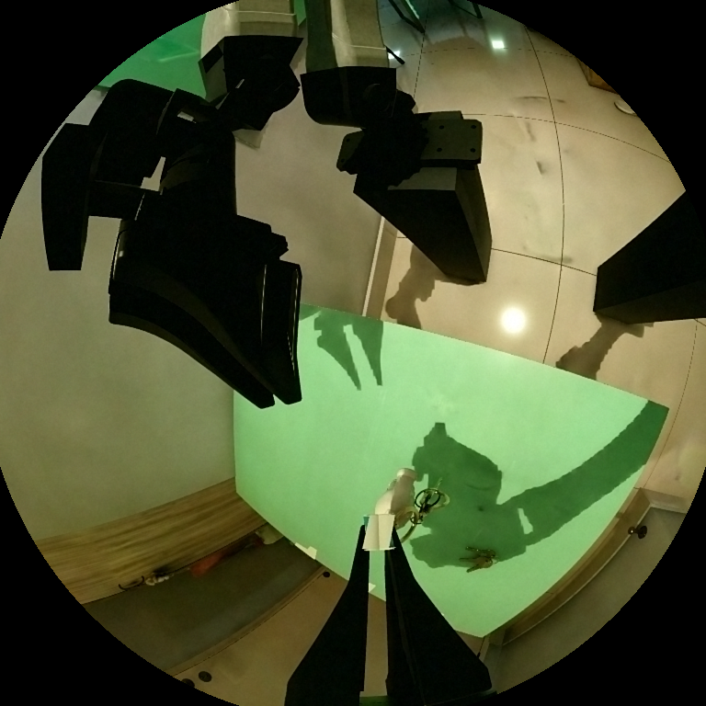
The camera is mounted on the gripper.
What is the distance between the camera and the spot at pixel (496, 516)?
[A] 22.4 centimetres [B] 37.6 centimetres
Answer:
[A] 22.4 centimetres
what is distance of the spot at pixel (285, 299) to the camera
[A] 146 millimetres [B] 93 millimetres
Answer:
[A] 146 millimetres
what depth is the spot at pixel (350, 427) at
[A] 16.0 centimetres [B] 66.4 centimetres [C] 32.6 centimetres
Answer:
[C] 32.6 centimetres
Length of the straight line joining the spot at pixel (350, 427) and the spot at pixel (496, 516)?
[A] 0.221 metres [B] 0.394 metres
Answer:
[A] 0.221 metres
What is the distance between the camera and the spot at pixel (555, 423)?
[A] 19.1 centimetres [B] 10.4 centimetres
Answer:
[A] 19.1 centimetres
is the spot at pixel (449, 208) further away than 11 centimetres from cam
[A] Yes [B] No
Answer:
[A] Yes
